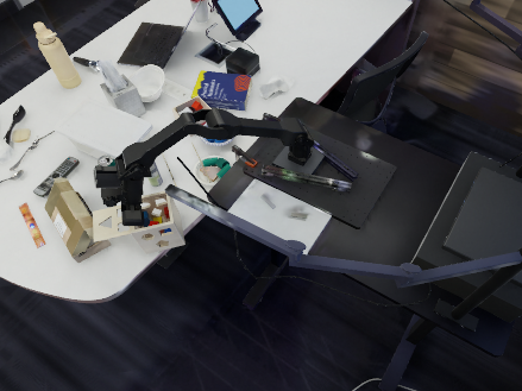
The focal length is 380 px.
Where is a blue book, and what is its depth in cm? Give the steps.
Pixel: (219, 90)
Endpoints: (193, 87), (249, 93)
Apparent span = sqrt((249 - 193)^2 + (93 - 87)^2) = 56 px
Actual span ≈ 25.0 cm
Depth = focal length * actual span / apparent span = 380 * 25.0 / 56 = 169.6 cm
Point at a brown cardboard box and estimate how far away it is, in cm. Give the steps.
Pixel: (64, 206)
Endpoints: (52, 186), (93, 254)
Apparent span = sqrt((93 - 52)^2 + (254 - 186)^2) = 79 px
Actual span ≈ 27.8 cm
Depth = focal length * actual span / apparent span = 380 * 27.8 / 79 = 133.7 cm
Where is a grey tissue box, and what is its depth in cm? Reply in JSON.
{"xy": [117, 95], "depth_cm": 152.7}
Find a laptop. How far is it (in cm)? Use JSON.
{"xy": [148, 38], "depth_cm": 190.0}
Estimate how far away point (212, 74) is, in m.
1.728
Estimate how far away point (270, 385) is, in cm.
184.3
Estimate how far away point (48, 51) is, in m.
1.577
